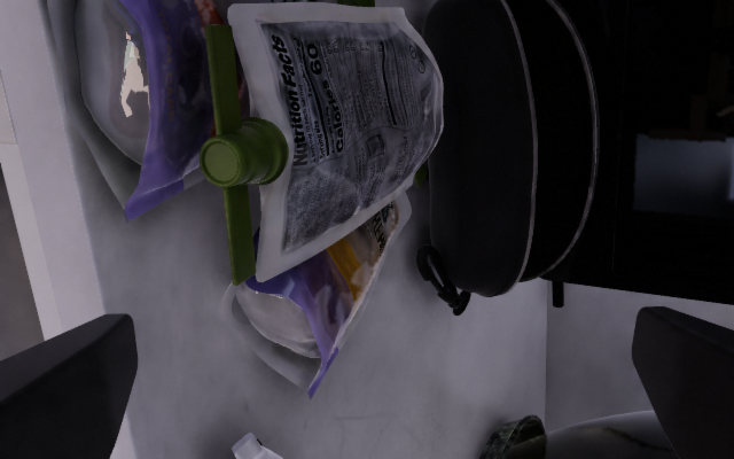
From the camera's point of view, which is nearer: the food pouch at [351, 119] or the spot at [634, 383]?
the food pouch at [351, 119]
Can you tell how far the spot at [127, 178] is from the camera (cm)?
17 cm
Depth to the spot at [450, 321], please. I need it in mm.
399 mm
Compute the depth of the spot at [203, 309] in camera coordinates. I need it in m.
0.21 m
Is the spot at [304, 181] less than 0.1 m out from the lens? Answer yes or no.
no
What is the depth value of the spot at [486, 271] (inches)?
13 in
